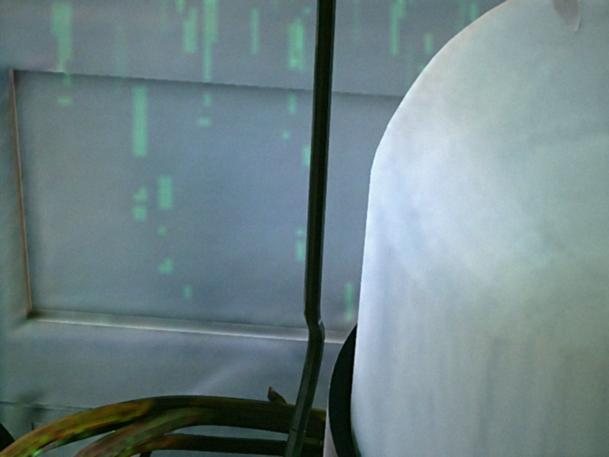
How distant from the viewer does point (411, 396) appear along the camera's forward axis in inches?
15.27

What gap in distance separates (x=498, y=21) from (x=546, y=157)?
0.05 meters

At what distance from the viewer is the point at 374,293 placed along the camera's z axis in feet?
1.29

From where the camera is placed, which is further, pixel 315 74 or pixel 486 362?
pixel 315 74

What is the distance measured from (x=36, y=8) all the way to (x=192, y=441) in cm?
18.5

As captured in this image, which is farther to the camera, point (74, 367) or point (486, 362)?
point (74, 367)

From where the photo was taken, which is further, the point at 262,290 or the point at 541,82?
the point at 262,290

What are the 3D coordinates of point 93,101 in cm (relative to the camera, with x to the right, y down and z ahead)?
(-7.9, -4.8, 72.7)

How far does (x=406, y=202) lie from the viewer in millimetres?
375

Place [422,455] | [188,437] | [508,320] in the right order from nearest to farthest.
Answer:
[508,320] < [422,455] < [188,437]

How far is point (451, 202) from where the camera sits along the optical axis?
1.198 ft

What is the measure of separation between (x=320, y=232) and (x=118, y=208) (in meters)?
0.29

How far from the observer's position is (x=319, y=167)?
471 mm

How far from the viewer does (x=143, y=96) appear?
2.375 feet

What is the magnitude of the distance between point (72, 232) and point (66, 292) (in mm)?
33

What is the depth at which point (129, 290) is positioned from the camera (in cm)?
78.7

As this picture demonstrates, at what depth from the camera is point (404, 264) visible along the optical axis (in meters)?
0.37

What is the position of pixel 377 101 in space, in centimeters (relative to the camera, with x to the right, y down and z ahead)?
(2.7, -4.7, 71.7)

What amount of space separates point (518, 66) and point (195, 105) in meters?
0.36

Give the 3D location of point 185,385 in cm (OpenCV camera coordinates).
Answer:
(-5.0, 6.6, 81.1)

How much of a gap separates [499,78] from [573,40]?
0.02 meters

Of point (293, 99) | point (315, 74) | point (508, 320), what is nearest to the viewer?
point (508, 320)

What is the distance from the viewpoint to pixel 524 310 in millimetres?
353
